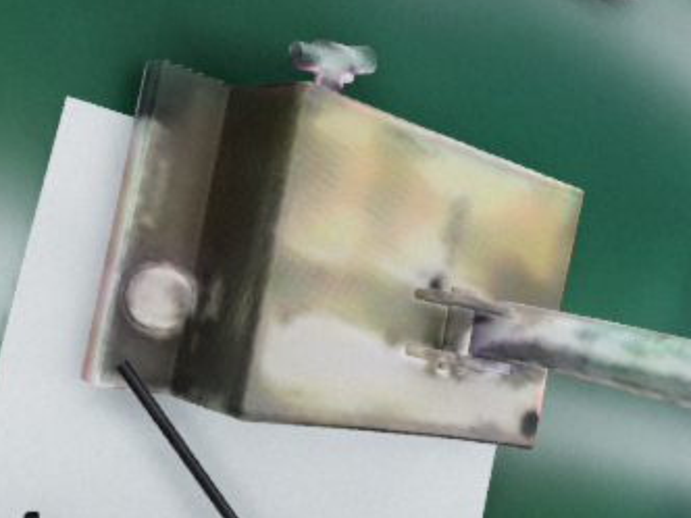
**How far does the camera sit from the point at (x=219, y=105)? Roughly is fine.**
about 9in

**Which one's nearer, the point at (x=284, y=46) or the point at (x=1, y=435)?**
the point at (x=1, y=435)

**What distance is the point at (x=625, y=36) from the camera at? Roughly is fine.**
about 12in

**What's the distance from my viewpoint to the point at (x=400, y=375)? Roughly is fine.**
about 8in

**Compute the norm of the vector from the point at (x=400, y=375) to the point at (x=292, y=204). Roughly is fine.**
about 2in

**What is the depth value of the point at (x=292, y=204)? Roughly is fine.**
about 8in

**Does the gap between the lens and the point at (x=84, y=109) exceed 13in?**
nope

